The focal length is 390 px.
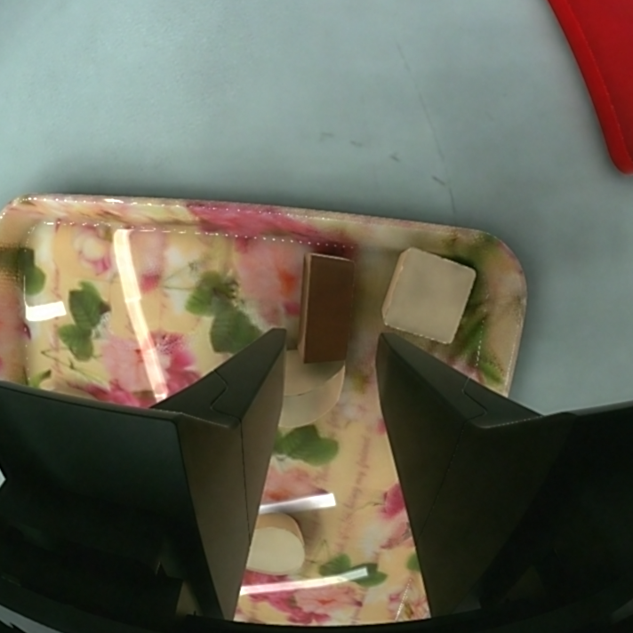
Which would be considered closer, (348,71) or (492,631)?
(492,631)

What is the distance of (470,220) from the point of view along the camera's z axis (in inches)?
5.64

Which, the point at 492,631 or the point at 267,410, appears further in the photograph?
the point at 267,410

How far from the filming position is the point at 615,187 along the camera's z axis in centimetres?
14.3

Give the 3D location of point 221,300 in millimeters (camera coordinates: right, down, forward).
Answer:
(-35, -6, 141)

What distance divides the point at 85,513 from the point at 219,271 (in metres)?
0.11

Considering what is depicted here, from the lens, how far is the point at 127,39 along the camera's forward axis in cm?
12.2

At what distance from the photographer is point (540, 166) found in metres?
0.14

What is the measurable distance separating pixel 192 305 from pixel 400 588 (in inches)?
7.16

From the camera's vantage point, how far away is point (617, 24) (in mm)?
124

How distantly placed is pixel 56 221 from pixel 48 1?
11.7 centimetres

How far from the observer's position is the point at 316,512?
16.1 centimetres

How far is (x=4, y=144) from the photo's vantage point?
127 millimetres

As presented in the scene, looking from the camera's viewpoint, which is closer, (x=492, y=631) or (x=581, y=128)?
(x=492, y=631)

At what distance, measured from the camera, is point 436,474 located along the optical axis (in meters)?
0.07

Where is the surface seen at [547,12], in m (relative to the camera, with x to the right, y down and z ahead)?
(0.114, -0.141, 0.124)

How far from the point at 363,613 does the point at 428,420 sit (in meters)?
0.18
